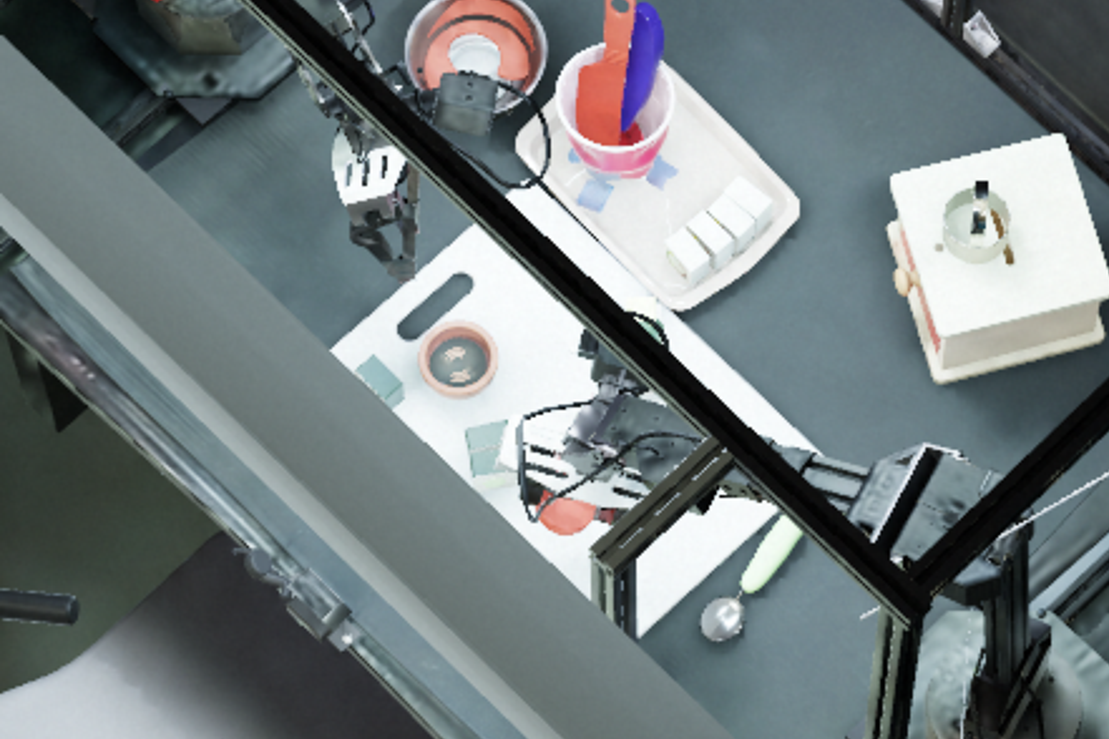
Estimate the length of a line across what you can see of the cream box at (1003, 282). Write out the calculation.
Real span: about 18.2 cm
Opposite edges: (970, 155), (1024, 361)
Span in pixels = sqrt((1024 - 970)^2 + (361 - 155)^2) = 213 px
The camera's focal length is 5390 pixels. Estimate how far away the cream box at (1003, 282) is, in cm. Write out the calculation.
Depth = focal length * real span / span in pixels = 5390 * 18.2 / 213 = 460.6 cm
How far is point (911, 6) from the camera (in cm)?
465.0
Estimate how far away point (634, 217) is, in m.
4.568
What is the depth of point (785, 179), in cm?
458.8
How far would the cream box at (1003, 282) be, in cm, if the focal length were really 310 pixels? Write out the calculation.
Depth = focal length * real span / span in pixels = 310 * 18.2 / 213 = 26.5 cm
